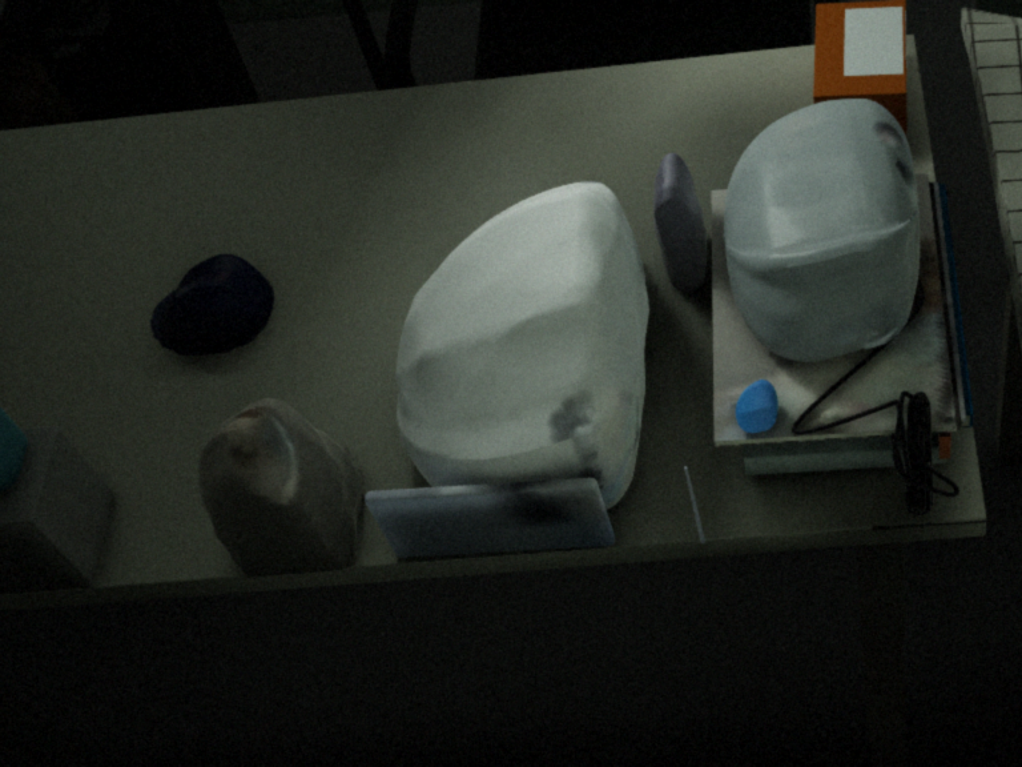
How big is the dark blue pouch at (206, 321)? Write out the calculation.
Real size ≈ 11.6 cm
Edge pixels: (177, 354), (254, 267)
Apparent size = √((254 − 177)² + (354 − 267)²) = 116 px
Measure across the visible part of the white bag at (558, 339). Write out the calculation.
Real size ≈ 21.8 cm
Edge pixels: (404, 320), (643, 350)
Apparent size = √((643 − 404)² + (350 − 320)²) = 241 px
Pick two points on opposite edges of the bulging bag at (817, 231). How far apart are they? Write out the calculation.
Real size ≈ 17.7 cm
Edge pixels: (725, 246), (919, 215)
Apparent size = √((919 − 725)² + (246 − 215)²) = 196 px
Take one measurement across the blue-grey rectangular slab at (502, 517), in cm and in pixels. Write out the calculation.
Real size ≈ 19.9 cm
Edge pixels: (379, 525), (606, 511)
Apparent size = √((606 − 379)² + (525 − 511)²) = 227 px
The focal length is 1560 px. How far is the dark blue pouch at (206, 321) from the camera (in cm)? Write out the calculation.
Distance = focal length × real size ÷ apparent size = 1560 × 11.6 ÷ 116 = 156.0 cm
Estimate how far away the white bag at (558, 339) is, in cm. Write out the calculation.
Distance = focal length × real size ÷ apparent size = 1560 × 21.8 ÷ 241 = 141.1 cm
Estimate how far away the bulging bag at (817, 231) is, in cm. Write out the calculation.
Distance = focal length × real size ÷ apparent size = 1560 × 17.7 ÷ 196 = 140.9 cm
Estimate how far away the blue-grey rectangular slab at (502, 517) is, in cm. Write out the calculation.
Distance = focal length × real size ÷ apparent size = 1560 × 19.9 ÷ 227 = 136.8 cm
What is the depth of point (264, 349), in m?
1.560
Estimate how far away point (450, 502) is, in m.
1.319
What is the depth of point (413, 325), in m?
1.389
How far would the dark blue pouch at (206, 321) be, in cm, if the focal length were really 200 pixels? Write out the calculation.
Distance = focal length × real size ÷ apparent size = 200 × 11.6 ÷ 116 = 20.0 cm
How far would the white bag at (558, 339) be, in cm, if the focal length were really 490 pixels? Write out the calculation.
Distance = focal length × real size ÷ apparent size = 490 × 21.8 ÷ 241 = 44.3 cm
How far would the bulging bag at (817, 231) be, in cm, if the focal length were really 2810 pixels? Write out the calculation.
Distance = focal length × real size ÷ apparent size = 2810 × 17.7 ÷ 196 = 253.8 cm
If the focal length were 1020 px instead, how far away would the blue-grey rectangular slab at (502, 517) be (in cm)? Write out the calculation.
Distance = focal length × real size ÷ apparent size = 1020 × 19.9 ÷ 227 = 89.4 cm
